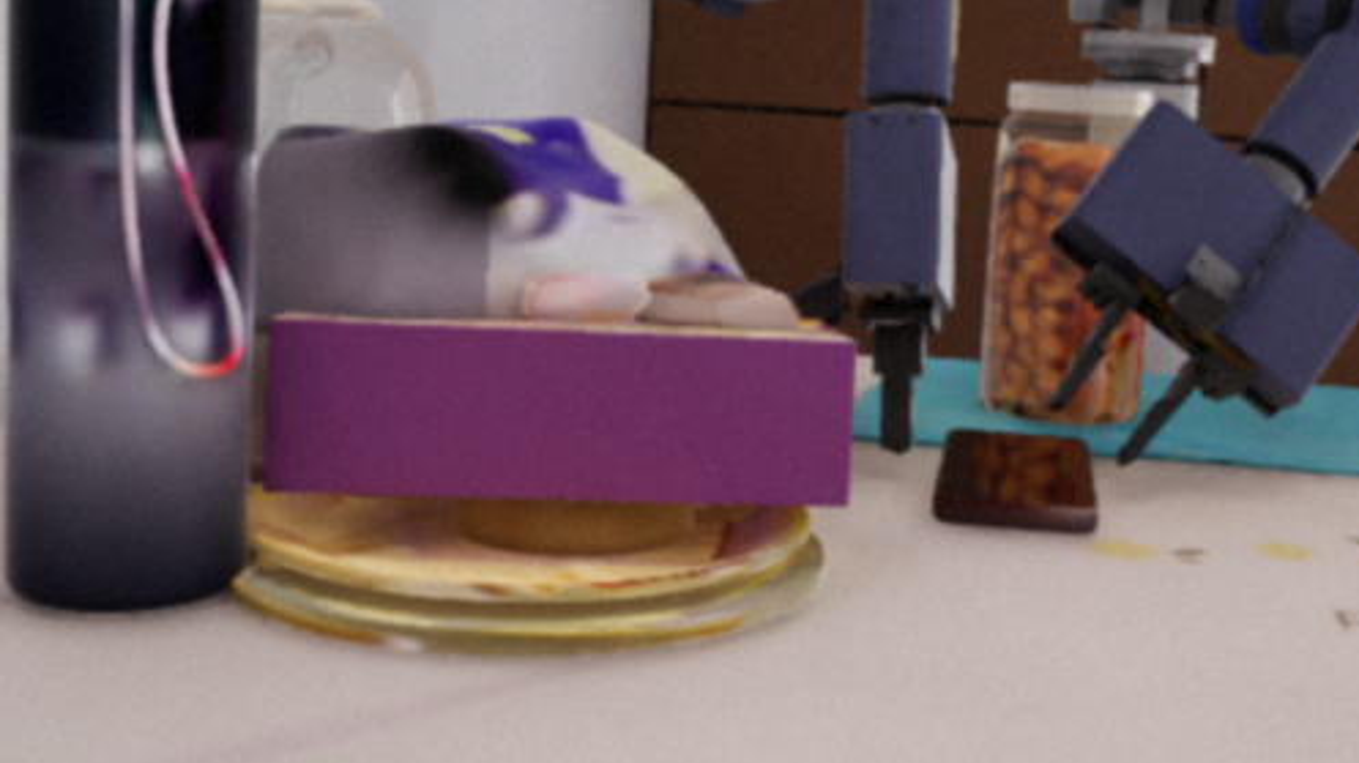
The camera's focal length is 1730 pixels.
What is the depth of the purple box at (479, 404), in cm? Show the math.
Physical span ≈ 22.1 cm
Endpoints: (265, 399), (853, 414)
Span in pixels = √((853 − 265)² + (414 − 399)²) = 588 px
Depth = focal length × physical span / span in pixels = 1730 × 22.1 / 588 = 65.0 cm
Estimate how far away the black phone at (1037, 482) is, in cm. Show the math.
Physical span ≈ 7.7 cm
Endpoints: (938, 475), (1095, 487)
Span in pixels = √((1095 − 938)² + (487 − 475)²) = 157 px
Depth = focal length × physical span / span in pixels = 1730 × 7.7 / 157 = 84.8 cm
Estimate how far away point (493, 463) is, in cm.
65.6
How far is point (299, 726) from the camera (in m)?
0.517
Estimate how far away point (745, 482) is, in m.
0.670
